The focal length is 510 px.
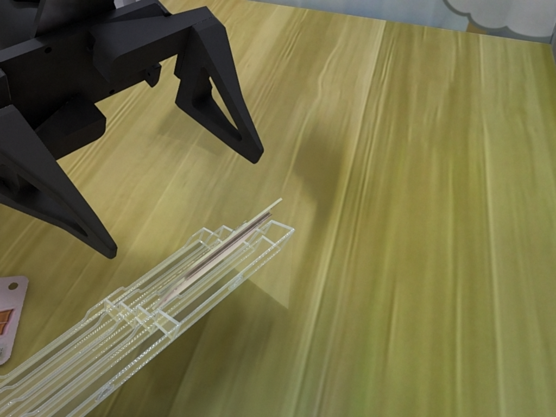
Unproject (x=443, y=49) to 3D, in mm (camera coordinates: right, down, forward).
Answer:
(229, -220, 702)

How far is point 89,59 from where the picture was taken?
0.900ft

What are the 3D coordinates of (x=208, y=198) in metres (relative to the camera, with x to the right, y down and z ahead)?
(-0.067, -0.009, 0.483)

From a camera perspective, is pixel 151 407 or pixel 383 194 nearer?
pixel 151 407

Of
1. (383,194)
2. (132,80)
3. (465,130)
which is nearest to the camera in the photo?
(132,80)

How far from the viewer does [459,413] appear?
34.3cm

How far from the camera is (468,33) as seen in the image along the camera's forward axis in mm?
738

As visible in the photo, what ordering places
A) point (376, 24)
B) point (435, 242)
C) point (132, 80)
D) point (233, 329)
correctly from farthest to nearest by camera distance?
1. point (376, 24)
2. point (435, 242)
3. point (233, 329)
4. point (132, 80)

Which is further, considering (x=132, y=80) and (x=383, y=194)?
(x=383, y=194)

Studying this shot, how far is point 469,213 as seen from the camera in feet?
1.57

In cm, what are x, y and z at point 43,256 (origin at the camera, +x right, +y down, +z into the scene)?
(-19.9, 4.0, 42.9)

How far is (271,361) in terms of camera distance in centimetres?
36.6

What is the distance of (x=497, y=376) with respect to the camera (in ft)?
1.19

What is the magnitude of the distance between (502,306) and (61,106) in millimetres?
353

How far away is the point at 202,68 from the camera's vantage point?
292mm

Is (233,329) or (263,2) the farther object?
(263,2)

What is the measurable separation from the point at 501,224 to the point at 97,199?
1.242 feet

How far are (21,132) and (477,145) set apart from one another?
1.536 ft

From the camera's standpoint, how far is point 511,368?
1.204ft

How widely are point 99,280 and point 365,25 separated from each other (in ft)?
1.79

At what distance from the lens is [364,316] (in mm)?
395

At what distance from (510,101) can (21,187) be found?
559 millimetres

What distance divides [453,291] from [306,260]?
12.3cm
